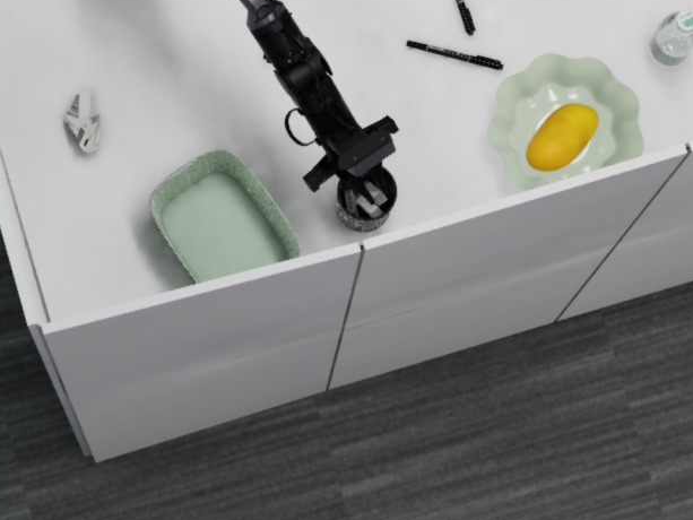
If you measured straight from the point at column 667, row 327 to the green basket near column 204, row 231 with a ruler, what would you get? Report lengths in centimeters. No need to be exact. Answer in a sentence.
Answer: Taking depth into account, the point at column 667, row 327 and the green basket near column 204, row 231 are 108 cm apart.
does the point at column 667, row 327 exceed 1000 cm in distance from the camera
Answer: no
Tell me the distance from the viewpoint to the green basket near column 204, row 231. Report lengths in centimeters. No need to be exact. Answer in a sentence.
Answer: The green basket near column 204, row 231 has a depth from the camera of 420 cm.
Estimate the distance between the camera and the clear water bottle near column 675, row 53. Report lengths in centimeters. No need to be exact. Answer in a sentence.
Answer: In this image, the depth of the clear water bottle near column 675, row 53 is roughly 418 cm.
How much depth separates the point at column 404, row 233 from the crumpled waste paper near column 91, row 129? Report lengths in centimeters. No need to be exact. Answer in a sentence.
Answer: With the point at column 404, row 233 set to zero depth, the crumpled waste paper near column 91, row 129 sits at 69 cm.
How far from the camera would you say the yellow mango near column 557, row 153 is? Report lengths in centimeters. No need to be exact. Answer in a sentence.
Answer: The camera's distance to the yellow mango near column 557, row 153 comes out to 419 cm.
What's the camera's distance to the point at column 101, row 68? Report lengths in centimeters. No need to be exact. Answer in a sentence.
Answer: The depth of the point at column 101, row 68 is 423 cm.
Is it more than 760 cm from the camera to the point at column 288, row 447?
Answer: no
